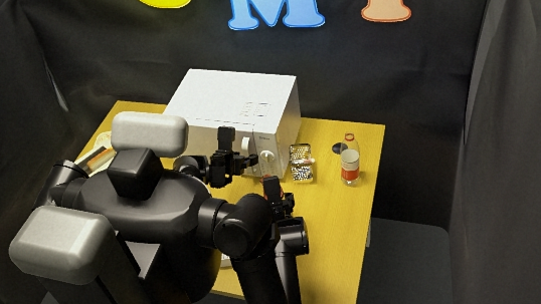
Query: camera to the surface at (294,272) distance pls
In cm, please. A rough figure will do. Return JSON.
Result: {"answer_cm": 126}
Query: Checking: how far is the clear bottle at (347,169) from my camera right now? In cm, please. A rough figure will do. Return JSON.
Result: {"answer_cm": 173}
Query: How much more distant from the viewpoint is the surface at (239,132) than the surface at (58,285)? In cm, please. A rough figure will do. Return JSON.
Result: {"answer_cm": 81}
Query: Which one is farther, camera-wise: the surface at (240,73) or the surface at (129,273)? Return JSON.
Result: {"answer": "surface at (240,73)"}
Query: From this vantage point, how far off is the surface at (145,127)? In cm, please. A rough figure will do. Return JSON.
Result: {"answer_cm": 103}
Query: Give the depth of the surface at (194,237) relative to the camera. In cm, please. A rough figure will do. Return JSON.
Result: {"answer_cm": 103}
